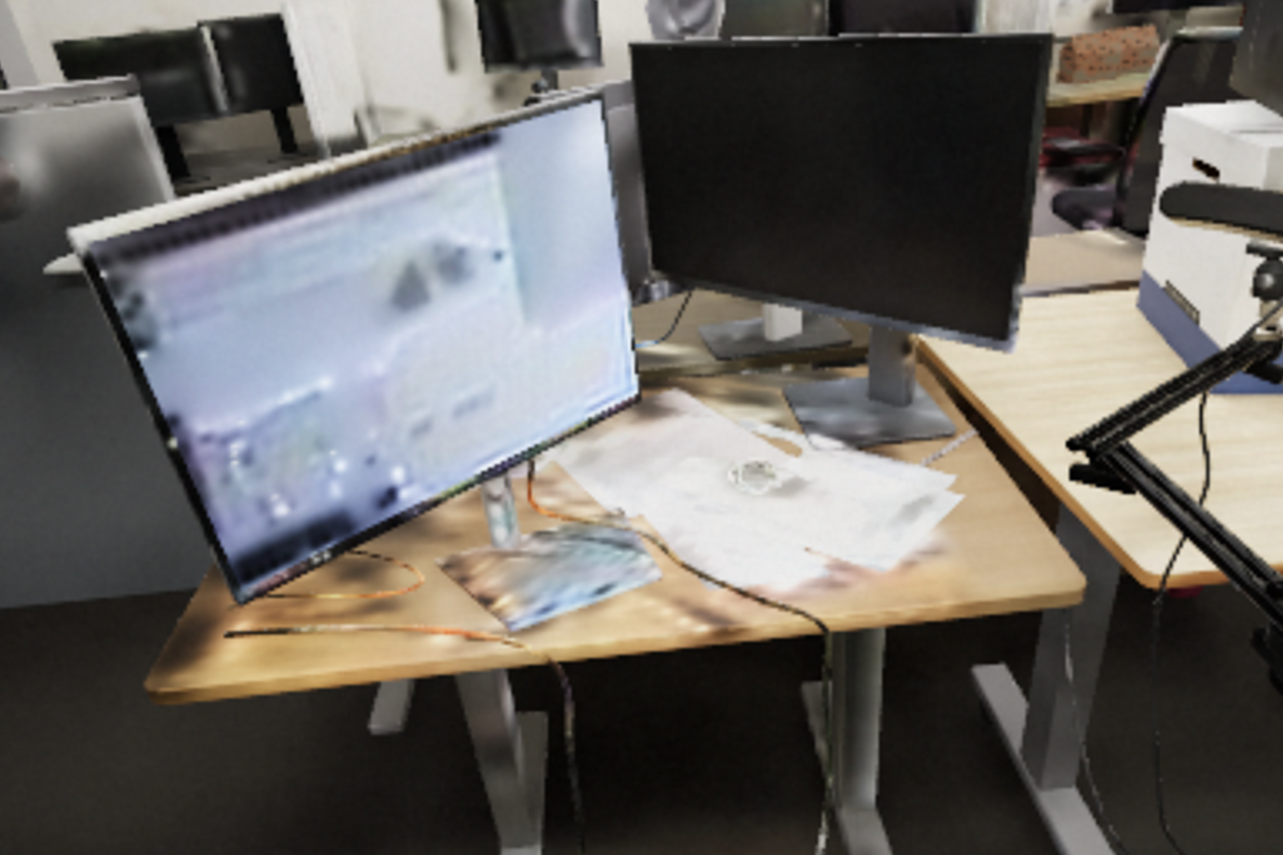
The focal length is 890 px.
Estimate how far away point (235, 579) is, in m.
0.833
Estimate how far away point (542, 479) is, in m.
1.235
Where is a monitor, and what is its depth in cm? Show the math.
Pixel: (880, 178)
Endpoints: (841, 37), (850, 447)
Size in pixels = √((850 − 841)² + (447 − 37)²) = 410 px
Real size ≈ 52.0 cm
Depth = focal length × real size / size in pixels = 890 × 52.0 / 410 = 112.9 cm
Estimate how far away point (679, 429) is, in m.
1.320
